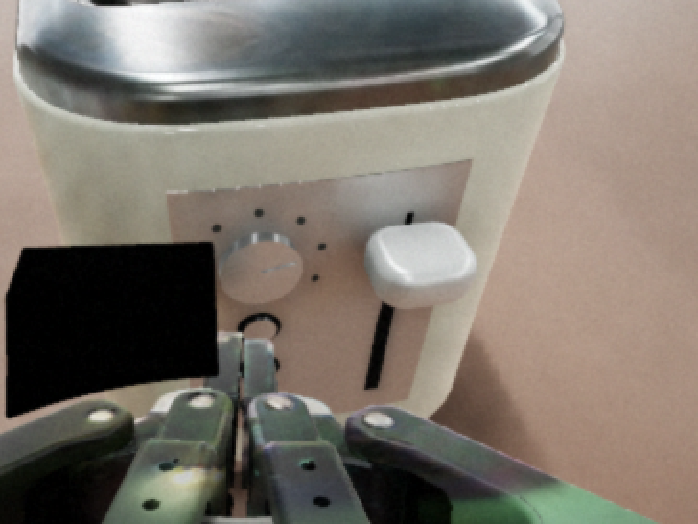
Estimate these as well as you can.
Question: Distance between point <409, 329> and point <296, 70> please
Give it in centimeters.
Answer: Roughly 9.9 cm

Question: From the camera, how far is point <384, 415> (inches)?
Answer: Roughly 4.7 in

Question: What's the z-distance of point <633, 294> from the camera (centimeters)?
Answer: Roughly 37.0 cm

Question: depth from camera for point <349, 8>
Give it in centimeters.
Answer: Roughly 16.6 cm

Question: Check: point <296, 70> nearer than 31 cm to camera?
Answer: Yes

